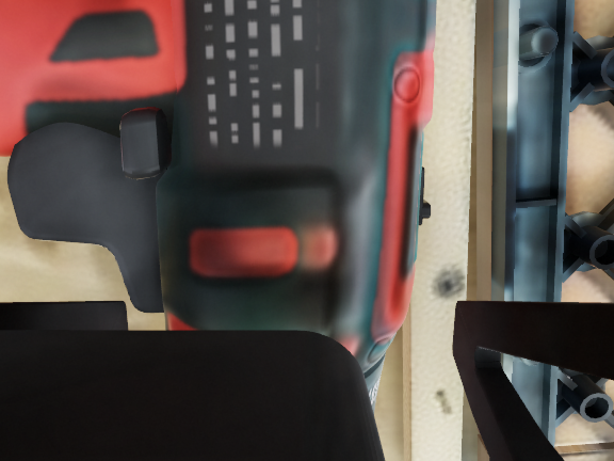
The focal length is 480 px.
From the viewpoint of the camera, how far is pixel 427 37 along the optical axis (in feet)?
0.33

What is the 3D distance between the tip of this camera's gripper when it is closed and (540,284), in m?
0.07

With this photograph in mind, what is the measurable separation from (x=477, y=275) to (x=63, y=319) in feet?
0.37

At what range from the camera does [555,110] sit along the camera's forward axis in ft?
0.40

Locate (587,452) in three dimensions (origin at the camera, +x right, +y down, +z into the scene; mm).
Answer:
(86, 68, 150)

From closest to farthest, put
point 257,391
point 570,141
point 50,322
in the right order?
point 257,391, point 50,322, point 570,141

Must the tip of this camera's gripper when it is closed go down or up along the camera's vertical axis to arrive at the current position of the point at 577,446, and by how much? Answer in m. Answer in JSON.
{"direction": "down", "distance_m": 0.043}

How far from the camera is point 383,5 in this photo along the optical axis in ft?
0.28

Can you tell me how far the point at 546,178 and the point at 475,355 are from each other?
2.07 inches

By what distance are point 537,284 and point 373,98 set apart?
0.08 m

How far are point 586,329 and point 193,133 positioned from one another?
74mm

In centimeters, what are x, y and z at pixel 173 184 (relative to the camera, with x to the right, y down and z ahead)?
(-2.7, -0.9, 9.8)

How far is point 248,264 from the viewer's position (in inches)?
3.65

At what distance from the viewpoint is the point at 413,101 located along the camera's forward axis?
0.10 m

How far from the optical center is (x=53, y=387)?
0.04 meters

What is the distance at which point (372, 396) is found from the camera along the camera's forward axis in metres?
0.11

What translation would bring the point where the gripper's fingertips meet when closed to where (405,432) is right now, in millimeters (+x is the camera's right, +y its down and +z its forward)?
(36, 41, 36)

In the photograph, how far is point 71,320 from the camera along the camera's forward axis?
3.58 inches

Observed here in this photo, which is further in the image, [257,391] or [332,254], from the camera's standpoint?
[332,254]

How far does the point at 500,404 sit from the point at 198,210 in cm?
7.2

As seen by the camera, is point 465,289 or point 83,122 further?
point 465,289

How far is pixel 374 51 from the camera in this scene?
8.8cm

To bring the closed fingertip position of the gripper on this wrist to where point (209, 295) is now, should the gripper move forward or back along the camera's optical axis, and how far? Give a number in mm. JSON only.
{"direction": "back", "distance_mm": 25}

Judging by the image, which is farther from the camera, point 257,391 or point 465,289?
point 465,289

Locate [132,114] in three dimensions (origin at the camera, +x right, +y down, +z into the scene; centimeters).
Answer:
(-3.4, -2.3, 9.4)

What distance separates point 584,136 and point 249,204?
3.67 inches

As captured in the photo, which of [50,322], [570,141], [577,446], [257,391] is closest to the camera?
[257,391]
